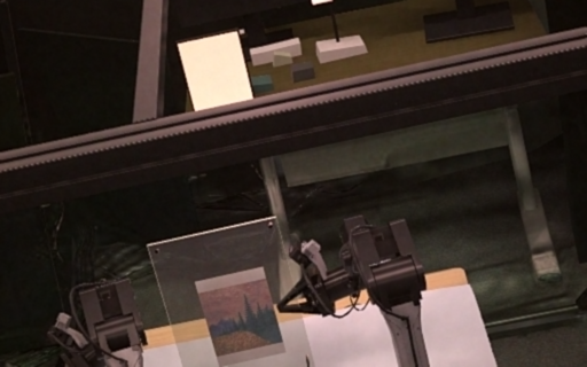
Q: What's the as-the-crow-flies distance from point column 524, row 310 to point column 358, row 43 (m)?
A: 0.86 meters.
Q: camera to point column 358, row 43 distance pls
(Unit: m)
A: 3.89 meters.
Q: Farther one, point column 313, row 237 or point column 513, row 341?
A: Point column 313, row 237.
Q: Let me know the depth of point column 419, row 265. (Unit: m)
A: 2.28 meters.
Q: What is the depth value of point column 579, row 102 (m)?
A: 3.68 meters.
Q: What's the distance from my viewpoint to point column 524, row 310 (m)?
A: 3.91 meters.
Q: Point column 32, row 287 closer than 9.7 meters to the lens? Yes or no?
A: Yes.
